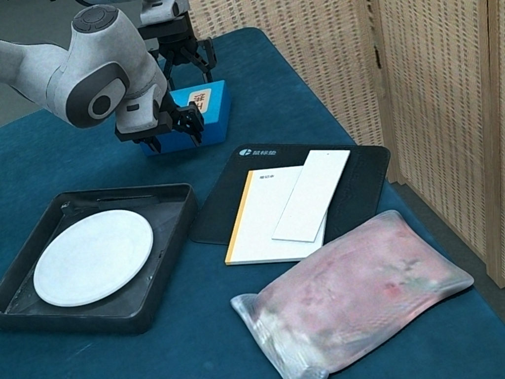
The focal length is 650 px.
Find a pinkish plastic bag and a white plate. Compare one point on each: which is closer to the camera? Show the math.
Pinkish plastic bag: at (324, 324), depth ≈ 82.8 cm
White plate: at (86, 258), depth ≈ 108.4 cm
Depths: 82.8 < 108.4
Closer to the camera: pinkish plastic bag
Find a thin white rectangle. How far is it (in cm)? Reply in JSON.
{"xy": [303, 219], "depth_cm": 99.8}
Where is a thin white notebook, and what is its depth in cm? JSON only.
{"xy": [257, 209], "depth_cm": 105.1}
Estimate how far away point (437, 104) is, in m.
1.576
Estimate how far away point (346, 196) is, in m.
1.027
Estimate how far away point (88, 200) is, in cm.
118.0
